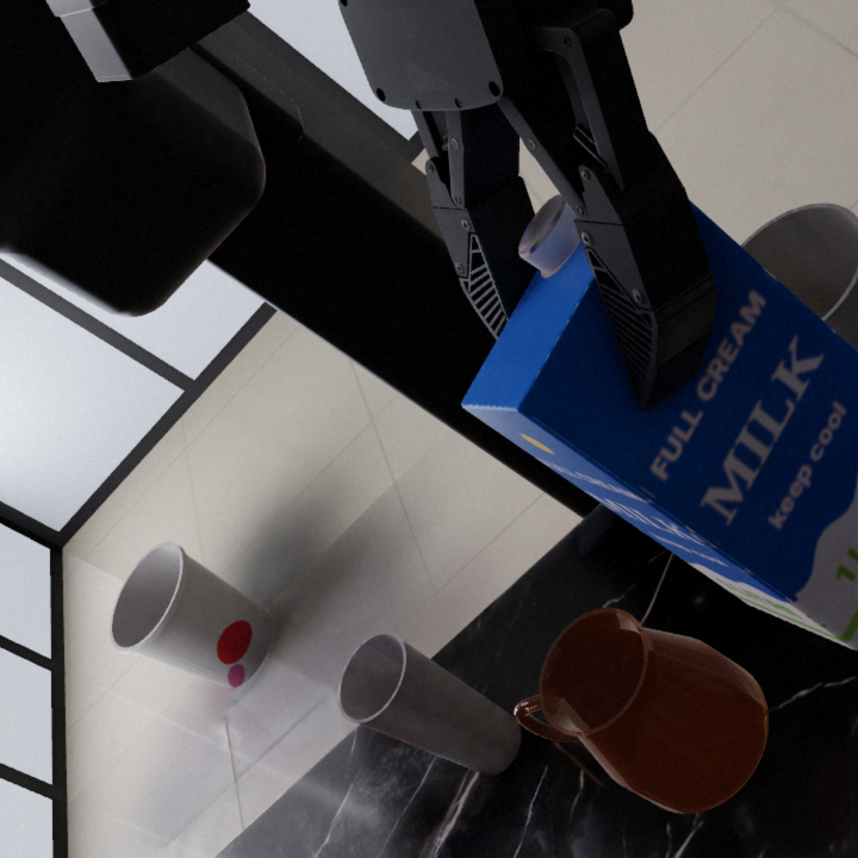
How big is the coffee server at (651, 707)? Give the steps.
Physical size ~ 13.6 cm
Opposite edges: (550, 647), (755, 769)
Apparent size = sqrt((755 - 550)**2 + (769 - 647)**2) = 239 px
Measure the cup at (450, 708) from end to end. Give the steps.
Physical size ~ 13.7 cm
Opposite edges: (344, 666), (520, 736)
Apparent size = sqrt((520 - 344)**2 + (736 - 666)**2) = 189 px
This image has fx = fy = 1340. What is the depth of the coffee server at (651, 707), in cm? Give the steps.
Depth = focal length * physical size / apparent size = 1340 * 13.6 / 239 = 76.3 cm
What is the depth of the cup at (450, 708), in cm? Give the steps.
Depth = focal length * physical size / apparent size = 1340 * 13.7 / 189 = 97.1 cm
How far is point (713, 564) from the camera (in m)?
0.525
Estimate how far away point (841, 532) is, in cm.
51.4
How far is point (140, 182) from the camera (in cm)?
95.1
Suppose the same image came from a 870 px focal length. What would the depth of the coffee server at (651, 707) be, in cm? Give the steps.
Depth = focal length * physical size / apparent size = 870 * 13.6 / 239 = 49.5 cm
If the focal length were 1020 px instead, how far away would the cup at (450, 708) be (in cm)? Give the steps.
Depth = focal length * physical size / apparent size = 1020 * 13.7 / 189 = 73.9 cm
